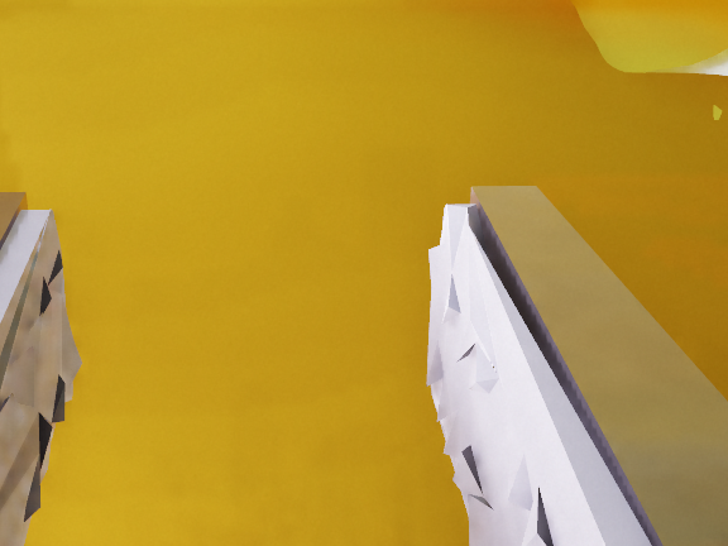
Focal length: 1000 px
Operator: Along the gripper's pointing direction, would the spot at (x=574, y=4) lie beyond a 0.3 m advance? Answer yes or no.
Robot: No.
Operator: Find the left/right offset of the spot at (x=600, y=221) relative to the tips of the gripper. [metres]
Robot: 0.056 m right.
Operator: Operator question: how far should I jog the arm left/right and up/down to center on the spot at (x=48, y=544)? [metres]
Robot: 0.028 m left, 0.063 m down.
Operator: What is the distance between the camera and the spot at (x=600, y=221)? [metres]
Robot: 0.161 m.
Operator: Approach-axis distance from fingertips to the spot at (x=48, y=544), please. [metres]
Robot: 0.046 m.
Operator: which way to nudge the arm for the spot at (x=574, y=4), left or right
Robot: Right.
